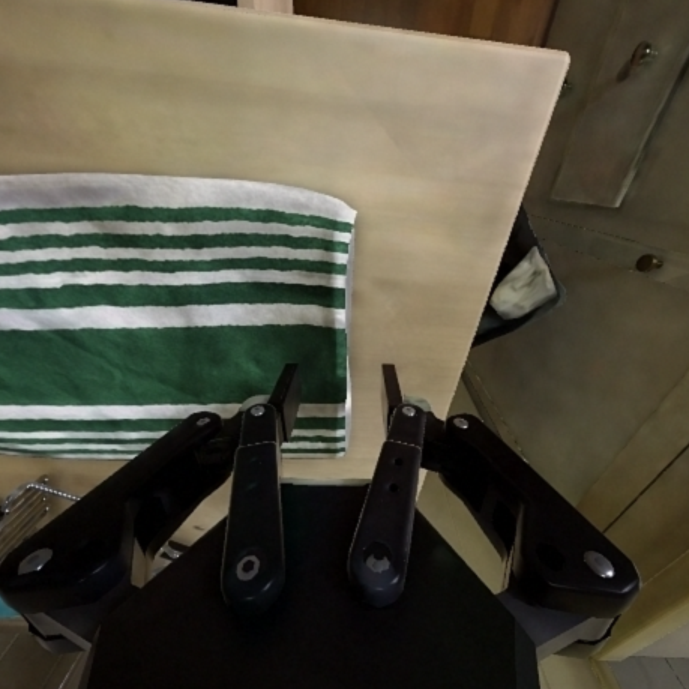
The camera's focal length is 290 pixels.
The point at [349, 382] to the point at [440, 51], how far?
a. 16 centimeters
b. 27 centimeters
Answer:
a. 16 centimeters
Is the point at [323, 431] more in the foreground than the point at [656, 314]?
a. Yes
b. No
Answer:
a. Yes
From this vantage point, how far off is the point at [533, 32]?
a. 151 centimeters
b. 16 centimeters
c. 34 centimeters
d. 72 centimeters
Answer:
d. 72 centimeters
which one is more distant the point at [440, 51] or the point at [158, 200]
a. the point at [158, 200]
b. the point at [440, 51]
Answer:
a. the point at [158, 200]
